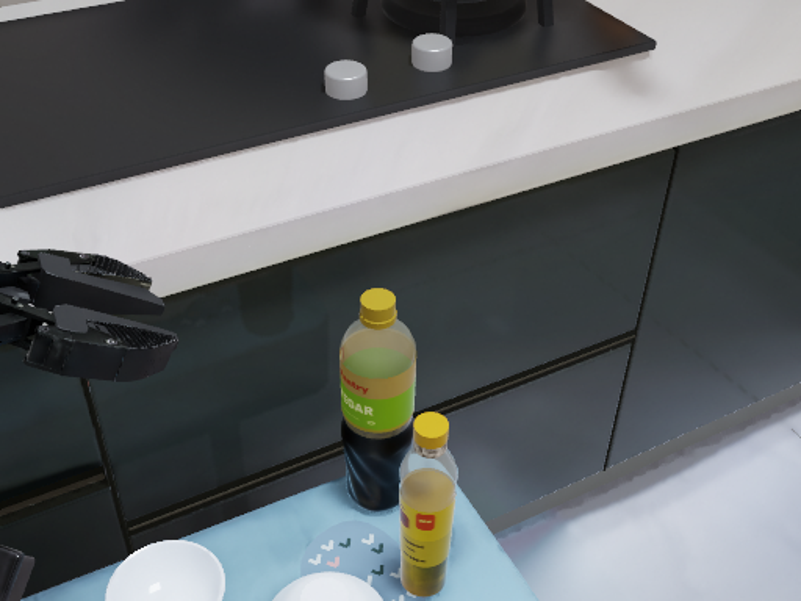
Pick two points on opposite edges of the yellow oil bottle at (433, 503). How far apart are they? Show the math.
Real size ≈ 4.6 cm
Endpoints: (399, 503), (455, 503)
Size in pixels = 455 - 399 = 56 px
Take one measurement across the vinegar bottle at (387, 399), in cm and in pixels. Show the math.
Real size ≈ 6.5 cm
Endpoints: (341, 399), (414, 399)
Size in pixels = 414 - 341 = 73 px
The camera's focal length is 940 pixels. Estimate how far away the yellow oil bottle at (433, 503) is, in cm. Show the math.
Depth = focal length · real size / size in pixels = 940 · 4.6 / 56 = 77.2 cm
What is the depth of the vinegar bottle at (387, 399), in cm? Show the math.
Depth = focal length · real size / size in pixels = 940 · 6.5 / 73 = 83.7 cm
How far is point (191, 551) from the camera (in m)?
0.836
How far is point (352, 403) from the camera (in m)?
0.819
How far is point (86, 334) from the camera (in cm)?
56.4
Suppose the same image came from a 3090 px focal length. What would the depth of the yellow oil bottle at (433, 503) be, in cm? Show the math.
Depth = focal length · real size / size in pixels = 3090 · 4.6 / 56 = 253.8 cm
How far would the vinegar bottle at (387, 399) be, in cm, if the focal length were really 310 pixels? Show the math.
Depth = focal length · real size / size in pixels = 310 · 6.5 / 73 = 27.6 cm
